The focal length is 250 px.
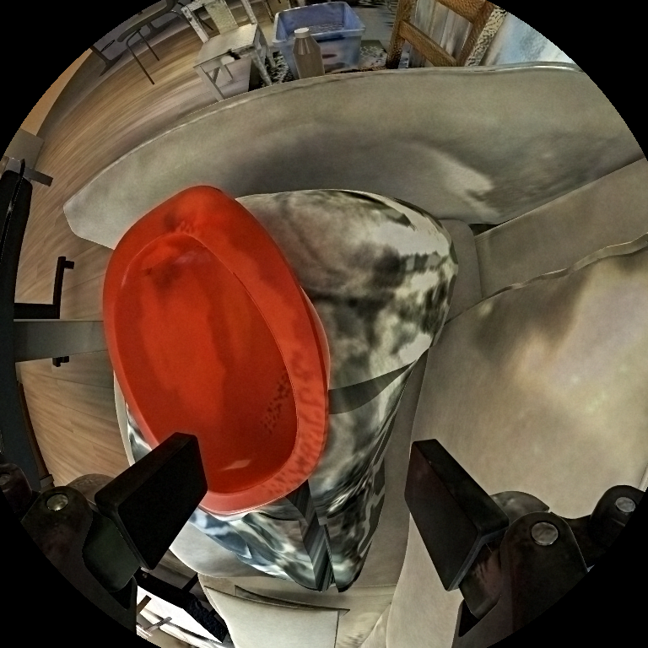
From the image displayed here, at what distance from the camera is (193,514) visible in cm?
28.1

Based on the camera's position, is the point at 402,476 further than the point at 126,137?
No

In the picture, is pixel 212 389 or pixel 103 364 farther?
pixel 103 364

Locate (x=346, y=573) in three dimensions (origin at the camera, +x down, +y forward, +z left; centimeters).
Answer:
(37.1, 23.8, -3.3)

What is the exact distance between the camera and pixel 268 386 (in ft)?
0.70

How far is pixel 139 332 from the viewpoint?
0.18 metres

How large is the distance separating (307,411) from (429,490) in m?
0.07

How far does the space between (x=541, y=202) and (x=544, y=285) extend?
0.35 meters

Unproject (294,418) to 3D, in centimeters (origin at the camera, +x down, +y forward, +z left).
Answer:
(7.8, 19.7, 2.5)

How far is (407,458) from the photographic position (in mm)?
395

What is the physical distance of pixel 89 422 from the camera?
94.2 centimetres

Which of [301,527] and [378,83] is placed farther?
[301,527]

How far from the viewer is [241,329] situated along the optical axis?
0.725 ft

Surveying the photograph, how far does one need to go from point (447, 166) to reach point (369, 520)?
1.632 feet

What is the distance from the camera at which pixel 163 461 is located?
4.3 cm

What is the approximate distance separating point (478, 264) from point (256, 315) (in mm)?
436

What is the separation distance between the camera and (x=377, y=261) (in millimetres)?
195
